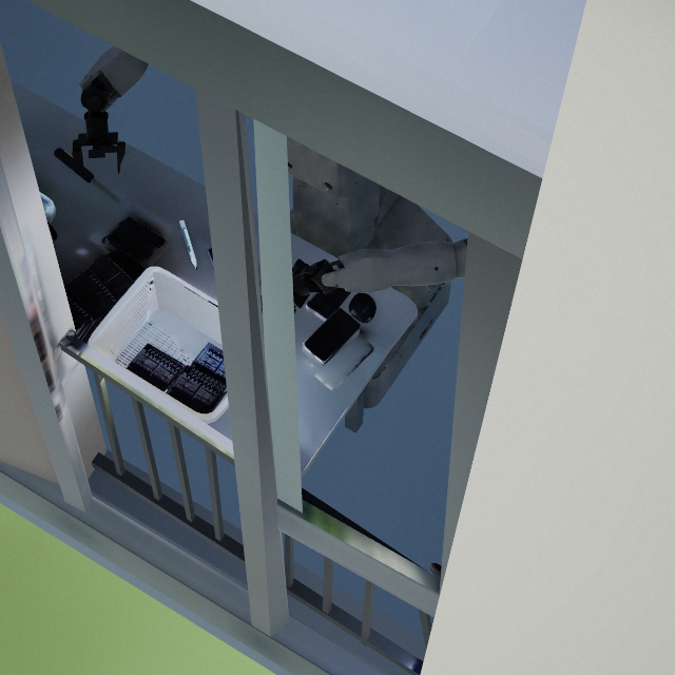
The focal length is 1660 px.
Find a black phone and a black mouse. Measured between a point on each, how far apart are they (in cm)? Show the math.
Black phone: at (330, 343), depth ≈ 422.7 cm
Black mouse: at (359, 305), depth ≈ 432.3 cm
Gap across the image ≈ 12.3 cm
Depth gap = 432.3 - 422.7 = 9.6 cm
Distance = √(gap across the image² + depth gap²) = √(12.3² + 9.6²) = 15.6 cm
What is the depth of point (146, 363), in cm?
423.7
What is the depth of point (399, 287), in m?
4.864
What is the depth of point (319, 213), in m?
4.432
